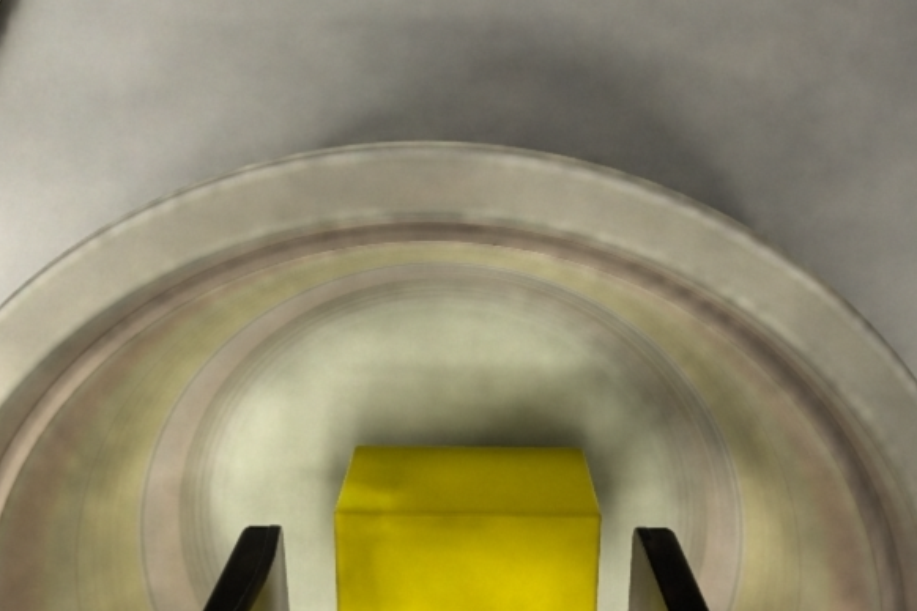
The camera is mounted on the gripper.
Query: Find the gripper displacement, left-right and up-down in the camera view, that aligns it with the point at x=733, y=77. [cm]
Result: 4.8 cm right / 8.0 cm up.
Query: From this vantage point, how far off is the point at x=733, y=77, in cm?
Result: 16.2 cm.
